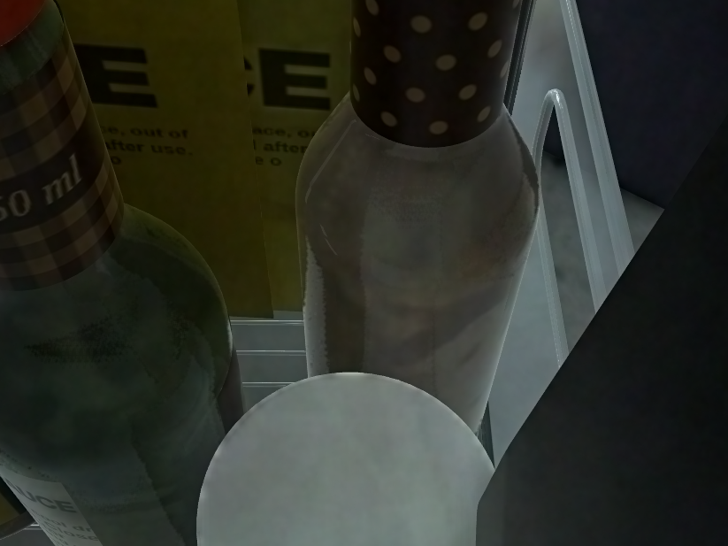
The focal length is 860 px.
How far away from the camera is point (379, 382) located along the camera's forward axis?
14.1 centimetres

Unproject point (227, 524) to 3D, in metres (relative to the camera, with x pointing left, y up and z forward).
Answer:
(0.020, -0.037, 0.127)

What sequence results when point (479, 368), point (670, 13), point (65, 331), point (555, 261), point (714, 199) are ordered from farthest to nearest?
point (555, 261), point (670, 13), point (479, 368), point (65, 331), point (714, 199)

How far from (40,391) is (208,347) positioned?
2.7 cm

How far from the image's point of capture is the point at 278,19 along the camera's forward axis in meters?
0.175

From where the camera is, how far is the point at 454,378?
0.596ft

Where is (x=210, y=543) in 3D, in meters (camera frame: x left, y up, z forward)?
(0.022, -0.039, 0.125)

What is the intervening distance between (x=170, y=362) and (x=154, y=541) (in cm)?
5.0

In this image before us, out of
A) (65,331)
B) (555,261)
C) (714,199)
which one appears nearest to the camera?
(714,199)

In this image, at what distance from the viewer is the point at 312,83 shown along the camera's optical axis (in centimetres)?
18.9

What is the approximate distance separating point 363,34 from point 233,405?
7.2 centimetres

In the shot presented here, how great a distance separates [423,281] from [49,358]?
0.206ft

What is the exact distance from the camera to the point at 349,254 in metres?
0.152

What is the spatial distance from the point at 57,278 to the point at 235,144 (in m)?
0.091

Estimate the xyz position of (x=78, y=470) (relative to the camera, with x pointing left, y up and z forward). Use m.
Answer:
(0.045, -0.031, 0.136)

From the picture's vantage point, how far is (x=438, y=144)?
0.138 m

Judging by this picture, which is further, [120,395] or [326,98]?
[326,98]

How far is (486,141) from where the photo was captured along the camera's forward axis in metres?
0.143

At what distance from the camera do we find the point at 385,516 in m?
0.128

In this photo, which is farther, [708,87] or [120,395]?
[708,87]

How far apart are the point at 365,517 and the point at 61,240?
0.059 metres

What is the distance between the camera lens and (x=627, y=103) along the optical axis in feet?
0.899

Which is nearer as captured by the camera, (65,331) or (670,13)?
(65,331)
